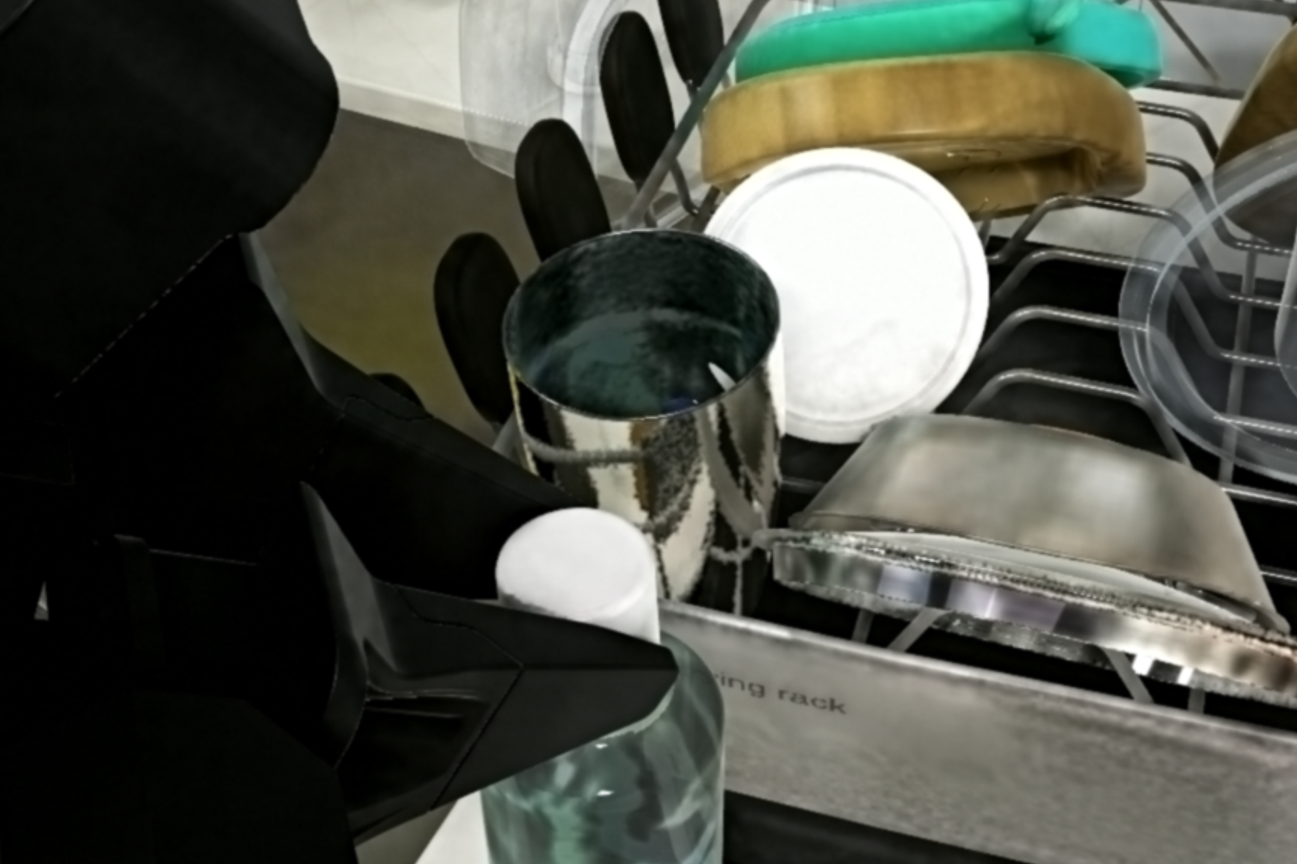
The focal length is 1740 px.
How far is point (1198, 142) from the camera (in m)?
0.76
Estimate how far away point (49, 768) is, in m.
0.15
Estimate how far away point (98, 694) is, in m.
0.17
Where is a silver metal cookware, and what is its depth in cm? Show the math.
Position in the image: (985, 459)
Edges: (846, 462), (1251, 548)
Size in the image = sqrt((1251 - 846)^2 + (548 - 462)^2) = 414 px
Actual size ≈ 9.9 cm
Depth = focal length * actual size / size in the image = 1740 * 9.9 / 414 = 41.6 cm
